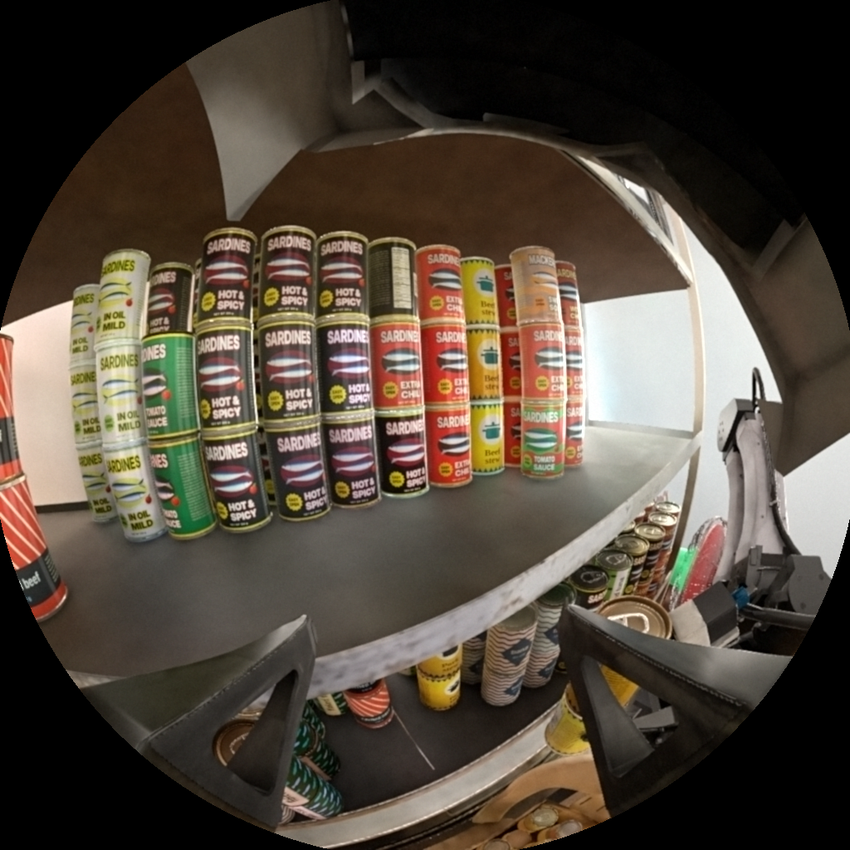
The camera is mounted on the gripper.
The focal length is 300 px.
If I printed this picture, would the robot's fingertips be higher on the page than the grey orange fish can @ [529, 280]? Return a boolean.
False.
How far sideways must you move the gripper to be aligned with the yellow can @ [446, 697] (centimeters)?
2.1 cm to the right, approximately.
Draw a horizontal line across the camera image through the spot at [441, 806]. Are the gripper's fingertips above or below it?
In the camera image, the gripper's fingertips are above the spot at [441, 806].
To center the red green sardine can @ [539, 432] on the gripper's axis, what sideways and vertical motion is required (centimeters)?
The gripper should go 12.0 cm to the right and 3.1 cm up.
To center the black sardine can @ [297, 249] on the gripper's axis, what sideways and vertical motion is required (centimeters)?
To center the black sardine can @ [297, 249] on the tool axis, the gripper moves 11.4 cm to the left and 20.0 cm up.
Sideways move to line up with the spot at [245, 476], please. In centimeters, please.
My estimate is 15.4 cm to the left.
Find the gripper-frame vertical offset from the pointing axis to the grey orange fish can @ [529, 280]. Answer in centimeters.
The TCP, moving up or down in gripper coordinates to center on the grey orange fish can @ [529, 280], needs to go 19.8 cm up.
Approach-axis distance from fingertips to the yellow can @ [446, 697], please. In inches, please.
Roughly 6.0 in.
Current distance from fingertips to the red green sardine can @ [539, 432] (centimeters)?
Around 26.7 cm, I'd say.
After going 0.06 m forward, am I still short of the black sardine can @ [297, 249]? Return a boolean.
True
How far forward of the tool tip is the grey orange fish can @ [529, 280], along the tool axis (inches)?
9.1 in in the pointing direction.
